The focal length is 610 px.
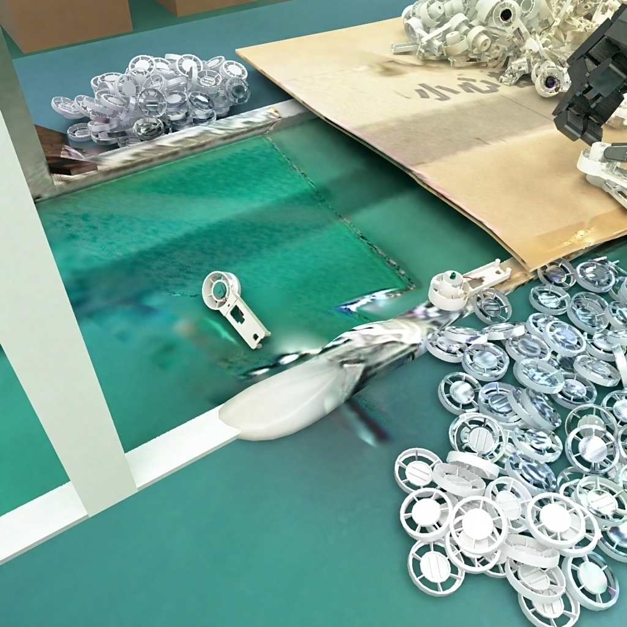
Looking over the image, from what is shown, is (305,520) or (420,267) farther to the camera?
(420,267)

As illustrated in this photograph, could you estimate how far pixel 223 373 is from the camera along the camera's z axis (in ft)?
1.878

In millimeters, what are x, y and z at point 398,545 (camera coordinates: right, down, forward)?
(61, 168, 443)

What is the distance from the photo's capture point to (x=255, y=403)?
0.507 metres

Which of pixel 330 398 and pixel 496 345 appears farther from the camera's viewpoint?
pixel 496 345

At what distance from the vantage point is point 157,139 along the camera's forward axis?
82.3 cm

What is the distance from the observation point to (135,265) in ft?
2.207

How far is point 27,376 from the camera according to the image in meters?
0.334

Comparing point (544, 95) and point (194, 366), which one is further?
point (544, 95)

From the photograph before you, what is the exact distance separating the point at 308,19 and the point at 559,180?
68.1 cm

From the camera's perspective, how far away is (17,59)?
1.023 metres

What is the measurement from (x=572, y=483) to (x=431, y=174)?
39.1 centimetres

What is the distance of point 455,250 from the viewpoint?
0.707 meters

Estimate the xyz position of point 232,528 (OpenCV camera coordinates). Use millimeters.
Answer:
(-59, 157, 448)

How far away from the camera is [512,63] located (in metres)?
0.958

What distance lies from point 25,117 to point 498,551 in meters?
0.631

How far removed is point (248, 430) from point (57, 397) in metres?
0.177
